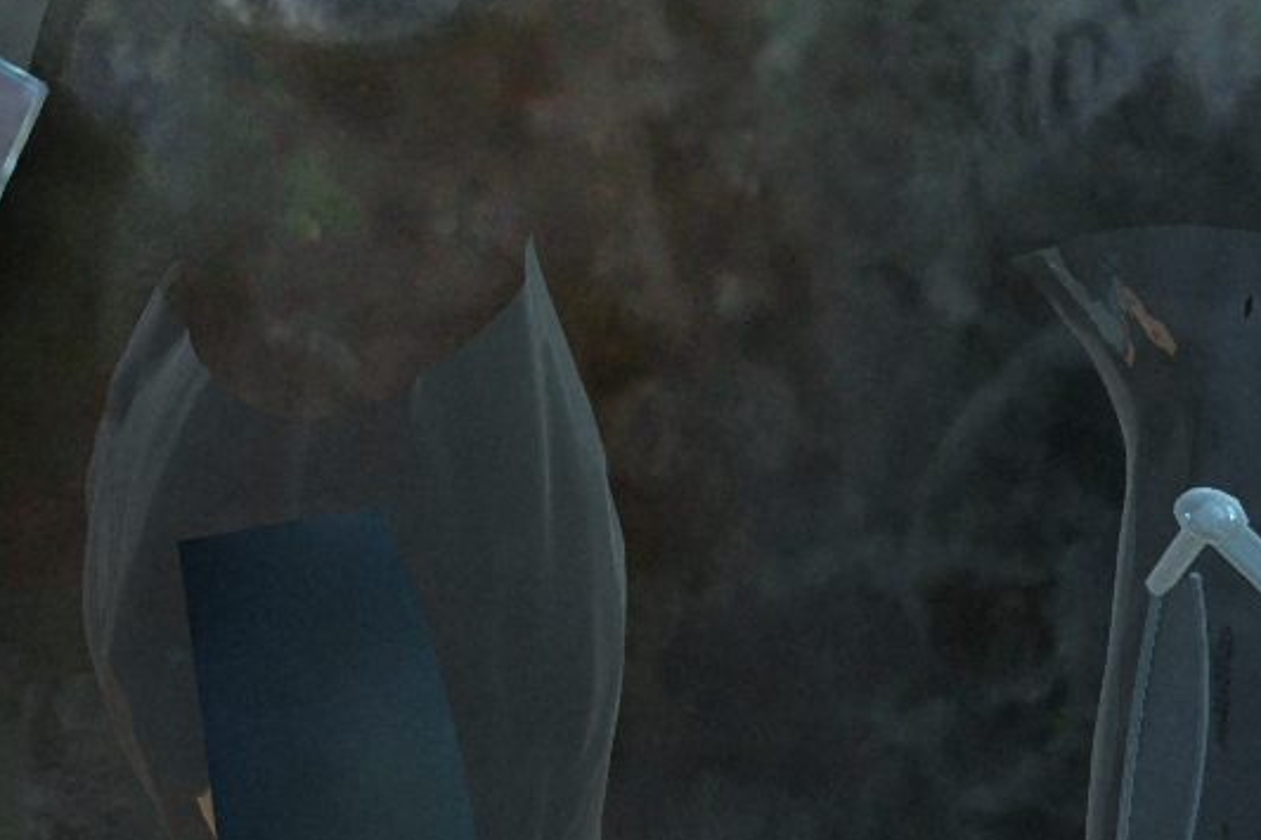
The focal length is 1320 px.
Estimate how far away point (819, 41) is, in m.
0.20
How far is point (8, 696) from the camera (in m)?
0.20
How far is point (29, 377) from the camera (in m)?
0.20
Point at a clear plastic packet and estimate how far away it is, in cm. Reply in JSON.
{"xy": [318, 739], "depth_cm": 9.5}
